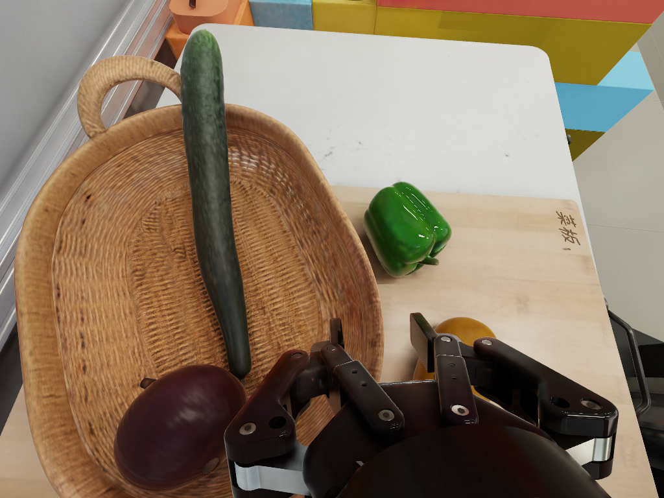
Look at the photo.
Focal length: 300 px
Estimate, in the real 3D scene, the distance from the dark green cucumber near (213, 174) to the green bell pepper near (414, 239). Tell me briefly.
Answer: I'd say 192 millimeters.
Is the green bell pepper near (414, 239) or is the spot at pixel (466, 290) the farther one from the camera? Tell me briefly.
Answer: the spot at pixel (466, 290)
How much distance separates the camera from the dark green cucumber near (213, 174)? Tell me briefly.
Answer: That's 271 millimeters.
